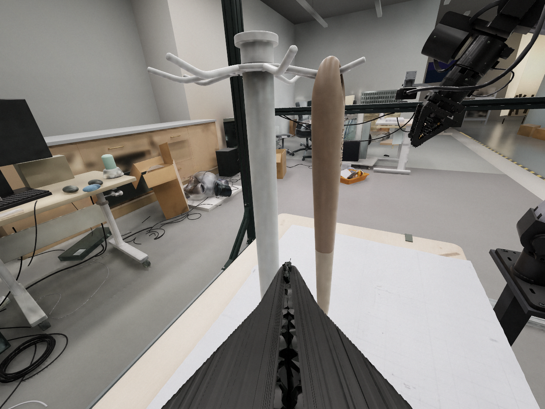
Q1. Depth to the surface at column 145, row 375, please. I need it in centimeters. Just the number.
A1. 37.6

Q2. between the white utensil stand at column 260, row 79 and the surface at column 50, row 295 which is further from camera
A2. surface at column 50, row 295

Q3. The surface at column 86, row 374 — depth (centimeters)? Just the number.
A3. 95.5

